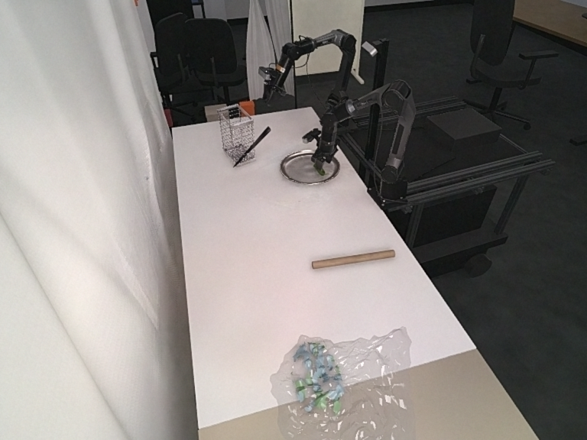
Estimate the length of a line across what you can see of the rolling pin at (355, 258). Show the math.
Real span ≈ 28.0 cm
Edge pixels: (312, 265), (395, 253)
Span in the image = √((395 − 312)² + (265 − 253)²) = 84 px
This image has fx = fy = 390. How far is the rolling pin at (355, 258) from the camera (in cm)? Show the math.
Depth = focal length × real span ÷ span in the image = 390 × 28.0 ÷ 84 = 130.0 cm
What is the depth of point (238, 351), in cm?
107.2
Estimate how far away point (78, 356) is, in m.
0.631
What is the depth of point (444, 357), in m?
1.044
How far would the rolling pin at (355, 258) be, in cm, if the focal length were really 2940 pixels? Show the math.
Depth = focal length × real span ÷ span in the image = 2940 × 28.0 ÷ 84 = 980.0 cm
